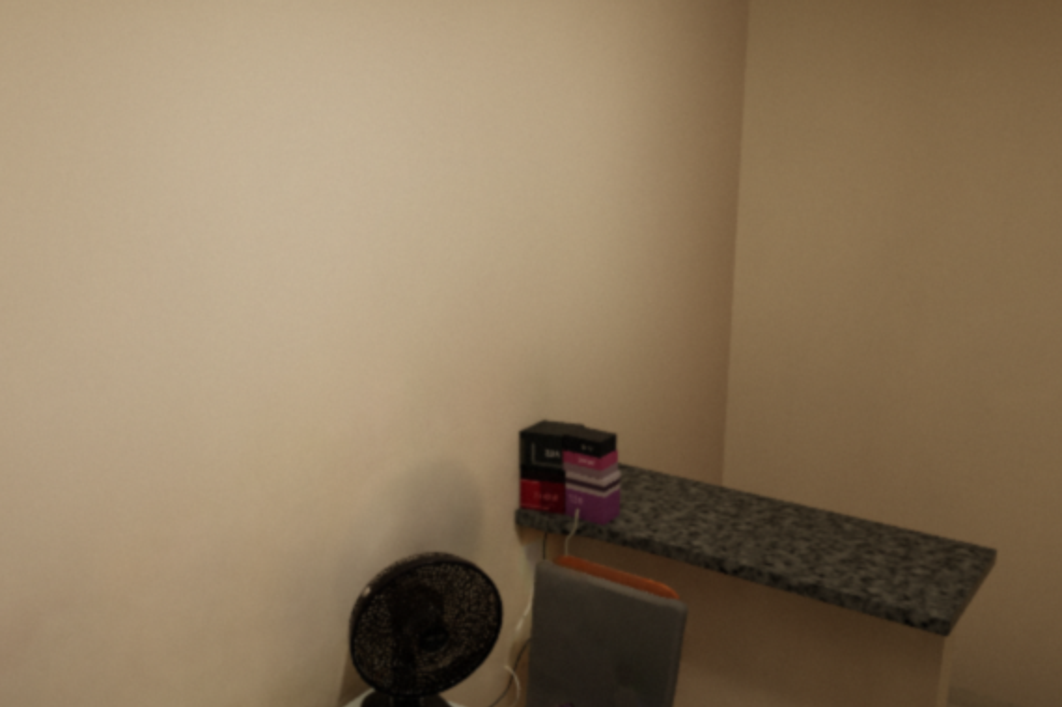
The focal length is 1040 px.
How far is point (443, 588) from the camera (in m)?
2.22
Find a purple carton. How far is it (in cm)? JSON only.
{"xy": [581, 489], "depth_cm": 294.0}
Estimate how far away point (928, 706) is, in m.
2.68
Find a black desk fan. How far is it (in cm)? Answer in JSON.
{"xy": [443, 609], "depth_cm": 222.1}
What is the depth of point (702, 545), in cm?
278.1
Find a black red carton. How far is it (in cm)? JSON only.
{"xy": [544, 448], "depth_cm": 297.2}
